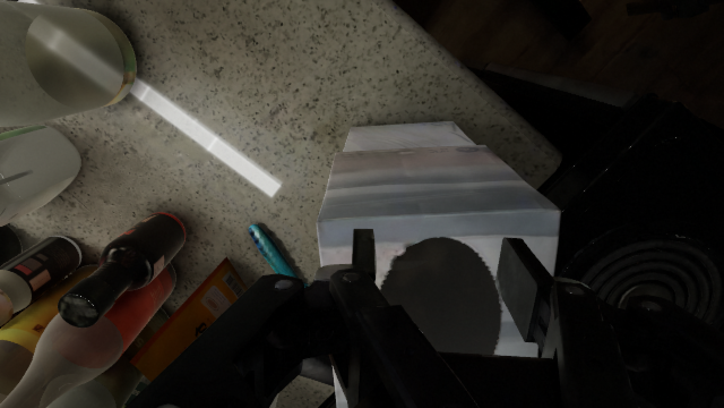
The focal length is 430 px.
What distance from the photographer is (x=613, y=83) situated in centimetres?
124.3

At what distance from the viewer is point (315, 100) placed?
0.432 metres

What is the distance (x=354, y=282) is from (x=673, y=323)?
0.082 metres

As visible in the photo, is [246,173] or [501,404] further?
[246,173]

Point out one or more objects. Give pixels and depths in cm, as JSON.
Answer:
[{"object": "black spice jar", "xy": [63, 255], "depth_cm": 46.8}, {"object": "small dark bottle", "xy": [123, 271], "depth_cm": 38.2}]

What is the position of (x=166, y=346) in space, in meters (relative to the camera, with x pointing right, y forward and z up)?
(-0.173, 0.382, -0.126)

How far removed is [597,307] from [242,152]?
395 mm

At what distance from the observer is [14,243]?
18.94 inches

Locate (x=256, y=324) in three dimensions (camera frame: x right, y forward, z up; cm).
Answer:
(-2.4, 9.9, -2.8)

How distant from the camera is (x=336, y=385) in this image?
231mm

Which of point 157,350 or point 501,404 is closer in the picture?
point 501,404

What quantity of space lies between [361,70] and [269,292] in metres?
0.346

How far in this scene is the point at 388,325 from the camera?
94mm

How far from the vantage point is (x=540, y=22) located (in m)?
1.190

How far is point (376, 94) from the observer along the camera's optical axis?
0.429 m

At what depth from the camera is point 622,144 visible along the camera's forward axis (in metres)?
0.392

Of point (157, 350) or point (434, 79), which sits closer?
point (157, 350)

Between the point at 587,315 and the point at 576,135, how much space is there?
16.30 inches
